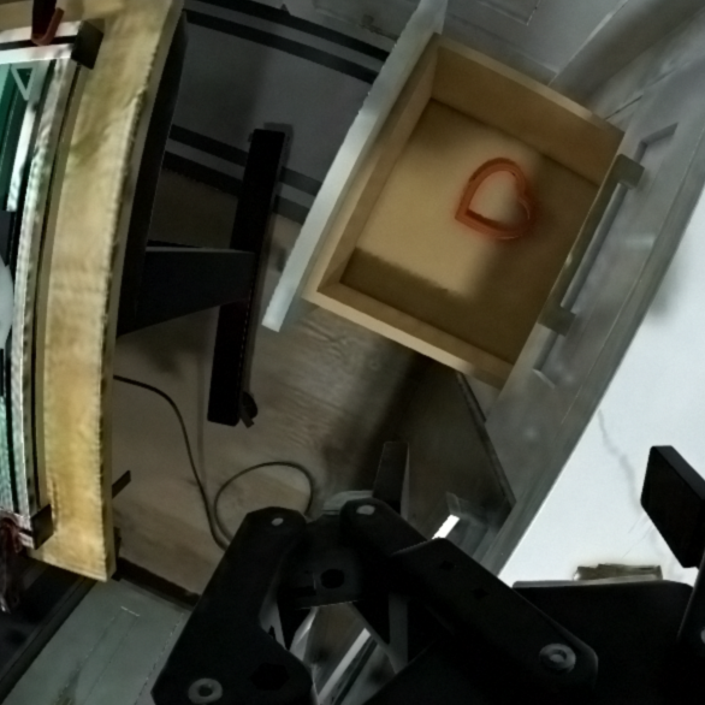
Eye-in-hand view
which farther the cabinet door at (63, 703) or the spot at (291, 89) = the spot at (291, 89)
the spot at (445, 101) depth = 26 inches
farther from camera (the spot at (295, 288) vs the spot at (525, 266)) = the spot at (525, 266)
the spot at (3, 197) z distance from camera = 17 inches
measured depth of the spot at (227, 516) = 50 inches
